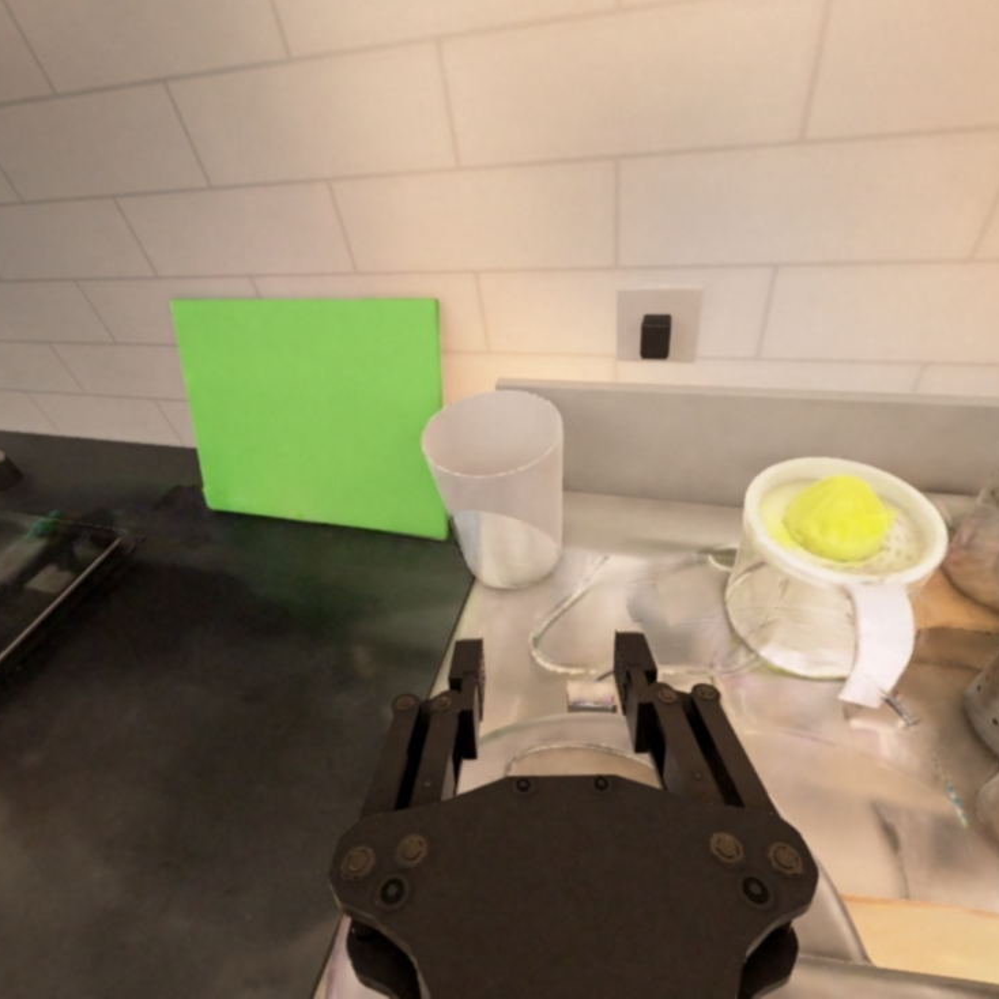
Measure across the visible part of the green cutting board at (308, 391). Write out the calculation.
Physical span ≈ 29.9 cm
Edge pixels: (308, 299), (309, 520)
Apparent span = √((309 - 308)² + (520 - 299)²) = 221 px
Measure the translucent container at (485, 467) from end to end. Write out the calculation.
Physical span ≈ 22.5 cm
Edge pixels: (492, 390), (492, 584)
Apparent span = 584 - 390 = 194 px
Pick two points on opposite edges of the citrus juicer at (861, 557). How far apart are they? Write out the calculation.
Physical span ≈ 19.5 cm
Edge pixels: (805, 458), (912, 649)
Apparent span = √((912 - 805)² + (649 - 458)²) = 219 px
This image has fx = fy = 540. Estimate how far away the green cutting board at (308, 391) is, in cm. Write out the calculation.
Depth = focal length × physical span / apparent span = 540 × 29.9 / 221 = 73.1 cm
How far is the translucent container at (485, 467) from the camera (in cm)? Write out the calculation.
Depth = focal length × physical span / apparent span = 540 × 22.5 / 194 = 62.6 cm
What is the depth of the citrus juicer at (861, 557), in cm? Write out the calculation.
Depth = focal length × physical span / apparent span = 540 × 19.5 / 219 = 48.1 cm
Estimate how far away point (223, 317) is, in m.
0.71
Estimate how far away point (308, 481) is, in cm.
74.7
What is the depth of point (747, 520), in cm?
48.7
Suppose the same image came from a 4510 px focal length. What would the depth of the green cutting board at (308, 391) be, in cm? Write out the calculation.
Depth = focal length × physical span / apparent span = 4510 × 29.9 / 221 = 610.2 cm
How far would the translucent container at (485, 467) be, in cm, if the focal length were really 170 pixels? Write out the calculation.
Depth = focal length × physical span / apparent span = 170 × 22.5 / 194 = 19.7 cm
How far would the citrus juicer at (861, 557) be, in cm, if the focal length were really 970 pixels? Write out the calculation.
Depth = focal length × physical span / apparent span = 970 × 19.5 / 219 = 86.4 cm
